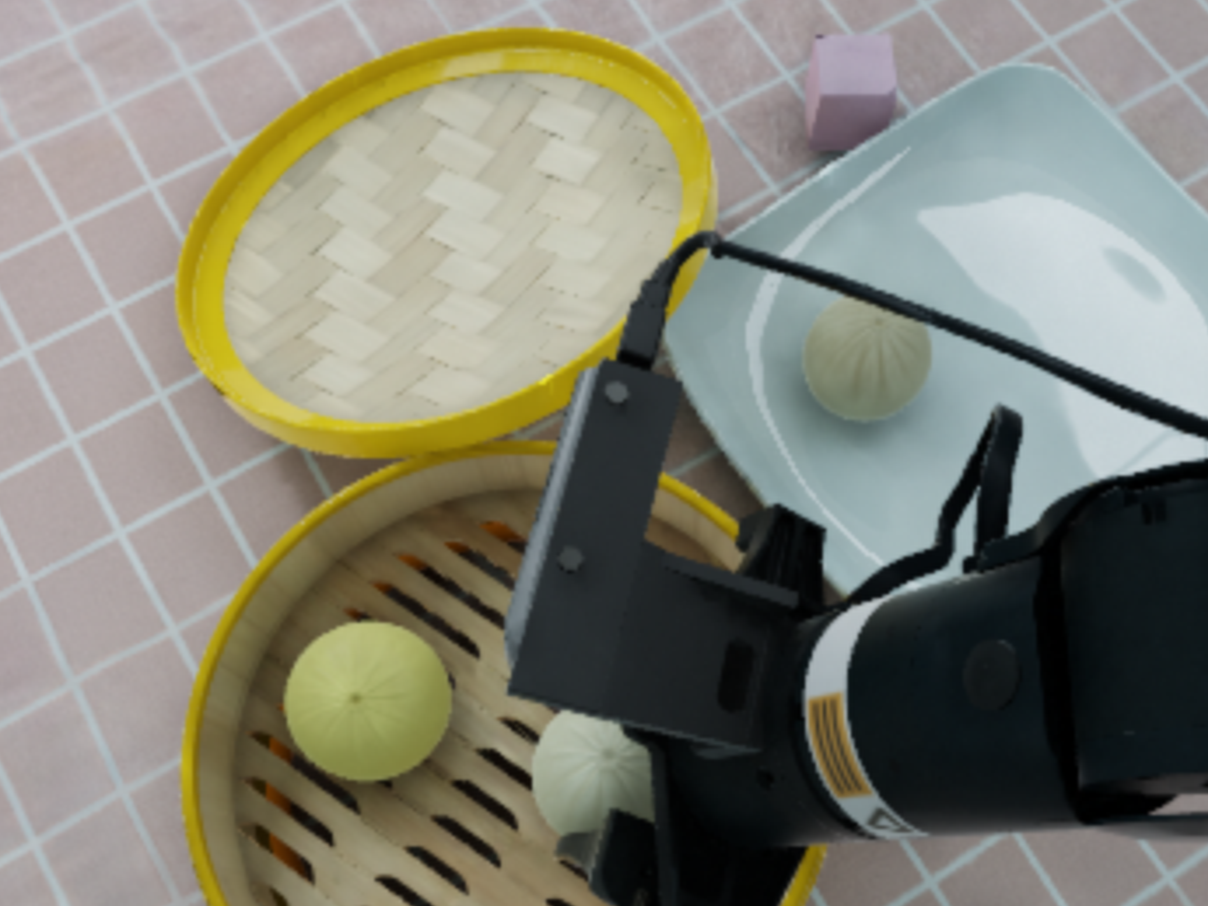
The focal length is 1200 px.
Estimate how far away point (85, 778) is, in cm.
45.6
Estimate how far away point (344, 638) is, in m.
0.413
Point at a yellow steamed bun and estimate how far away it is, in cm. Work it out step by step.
Location: (351, 725)
Edge pixels: (283, 701), (450, 701)
Size in pixels = 450 - 283 = 167 px
Physical size ≈ 5.6 cm
Depth = focal length · physical size / size in pixels = 1200 · 5.6 / 167 = 40.2 cm
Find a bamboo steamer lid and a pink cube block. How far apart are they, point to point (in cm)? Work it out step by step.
Bamboo steamer lid: at (393, 281), depth ≈ 50.0 cm
Pink cube block: at (863, 99), depth ≈ 52.1 cm
Gap in the image plane ≈ 21.5 cm
Depth gap = 52.1 - 50.0 = 2.1 cm
Straight-line distance = √(gap in the image plane² + depth gap²) = √(21.5² + 2.1²) = 21.6 cm
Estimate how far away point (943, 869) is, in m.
0.456
